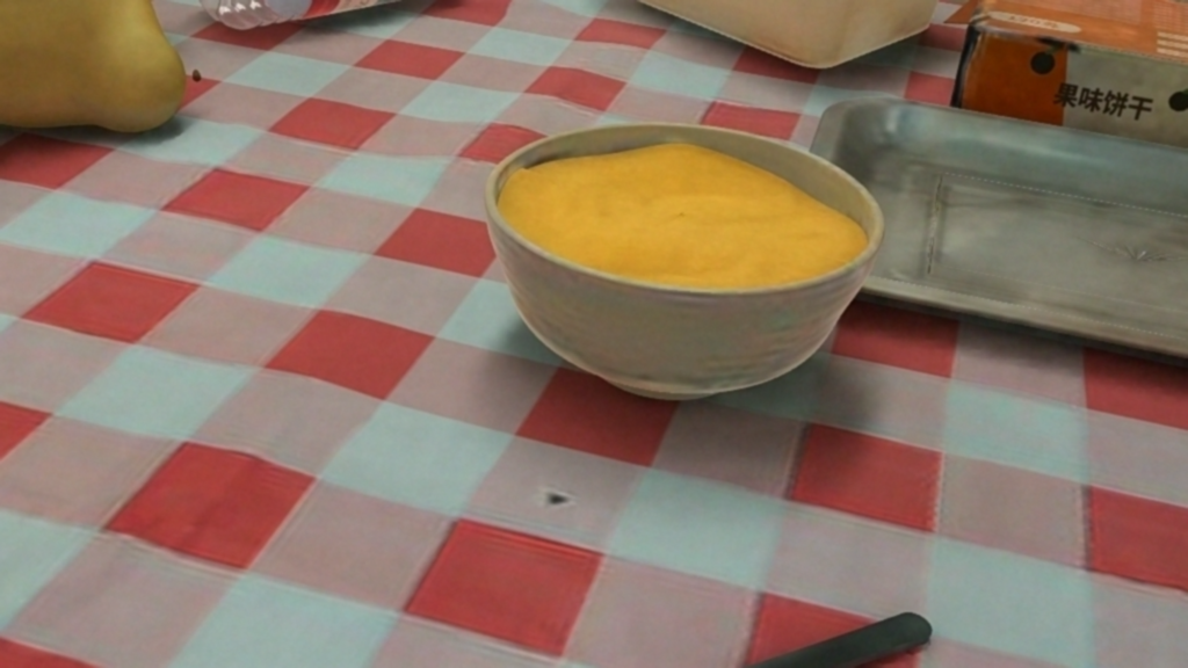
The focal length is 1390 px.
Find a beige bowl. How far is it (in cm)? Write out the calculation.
Location: (689, 347)
Edges: (498, 260), (875, 260)
Size in pixels = 875 - 498 = 377 px
True size ≈ 10.4 cm
Depth = focal length * true size / size in pixels = 1390 * 10.4 / 377 = 38.3 cm
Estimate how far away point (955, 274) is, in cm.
50.0
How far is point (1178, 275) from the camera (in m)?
0.516
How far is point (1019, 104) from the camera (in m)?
0.607
